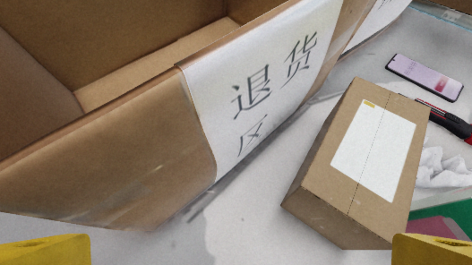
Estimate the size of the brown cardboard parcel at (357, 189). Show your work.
Real size: about 24.2 cm
Opposite edges: (330, 241), (406, 97)
Apparent size = sqrt((406 - 330)^2 + (241 - 97)^2) = 163 px
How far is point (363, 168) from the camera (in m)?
0.258
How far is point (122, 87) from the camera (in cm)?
48.7
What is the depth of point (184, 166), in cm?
22.3
